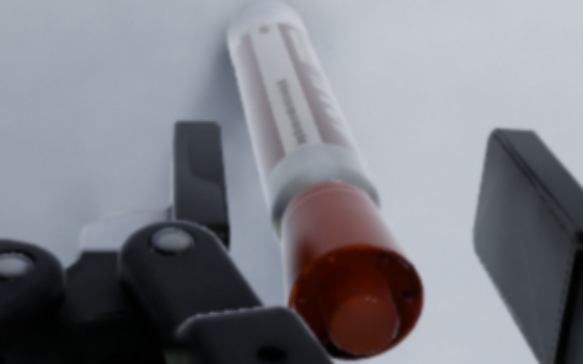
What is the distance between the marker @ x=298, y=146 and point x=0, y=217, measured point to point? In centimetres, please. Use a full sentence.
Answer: Measured point to point, the marker @ x=298, y=146 and point x=0, y=217 are 11.4cm apart.
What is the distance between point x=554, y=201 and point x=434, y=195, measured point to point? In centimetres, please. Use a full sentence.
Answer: Measured point to point, point x=554, y=201 and point x=434, y=195 are 12.5cm apart.
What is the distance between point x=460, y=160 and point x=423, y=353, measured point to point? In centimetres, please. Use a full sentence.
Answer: Measured point to point, point x=460, y=160 and point x=423, y=353 are 5.7cm apart.
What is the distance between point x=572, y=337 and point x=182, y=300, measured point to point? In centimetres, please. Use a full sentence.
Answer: Measured point to point, point x=572, y=337 and point x=182, y=300 are 5.7cm apart.
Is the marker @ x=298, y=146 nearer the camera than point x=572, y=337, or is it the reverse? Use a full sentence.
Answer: For the marker @ x=298, y=146 versus point x=572, y=337, closer to the camera is point x=572, y=337.
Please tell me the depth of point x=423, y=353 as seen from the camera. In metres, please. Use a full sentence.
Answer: Measured from the camera, point x=423, y=353 is 0.294m away.
